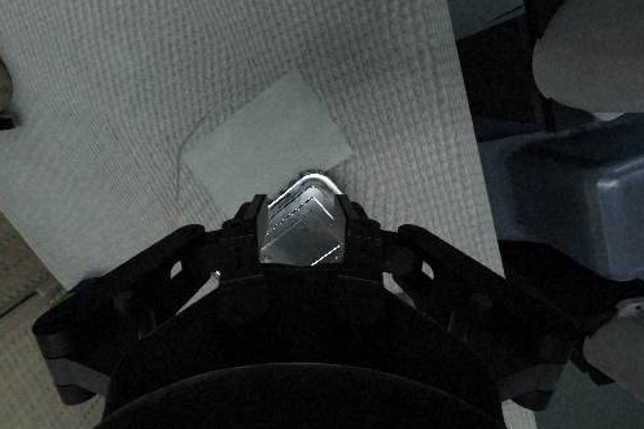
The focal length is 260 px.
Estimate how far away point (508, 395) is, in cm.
6.1
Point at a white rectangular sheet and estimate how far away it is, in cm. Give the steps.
Pixel: (284, 138)
Edge pixels: (208, 190), (325, 109)
Span in pixels = sqrt((325 - 208)^2 + (190 - 109)^2) = 142 px
Physical span: about 21.5 cm
Distance from the camera = focal length * physical span / span in pixels = 260 * 21.5 / 142 = 39.4 cm
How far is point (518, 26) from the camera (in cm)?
31.4
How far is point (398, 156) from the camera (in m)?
0.370
